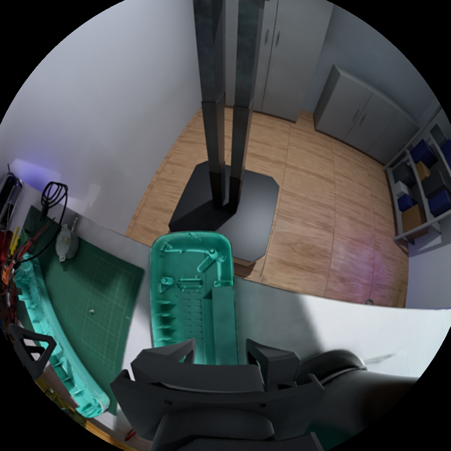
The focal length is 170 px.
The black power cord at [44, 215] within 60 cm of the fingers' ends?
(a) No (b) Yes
b

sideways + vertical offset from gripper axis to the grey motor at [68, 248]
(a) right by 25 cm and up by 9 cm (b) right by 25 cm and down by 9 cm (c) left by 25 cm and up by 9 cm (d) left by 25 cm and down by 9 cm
c

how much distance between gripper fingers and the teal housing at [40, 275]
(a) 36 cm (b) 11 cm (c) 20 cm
a

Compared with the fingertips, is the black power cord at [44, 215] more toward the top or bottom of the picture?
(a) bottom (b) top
b

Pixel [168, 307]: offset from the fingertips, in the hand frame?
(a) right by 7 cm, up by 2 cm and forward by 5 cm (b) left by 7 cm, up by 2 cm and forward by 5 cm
b

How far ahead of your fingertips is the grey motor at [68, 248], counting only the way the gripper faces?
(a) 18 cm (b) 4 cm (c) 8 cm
b

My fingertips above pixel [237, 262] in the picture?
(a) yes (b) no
b

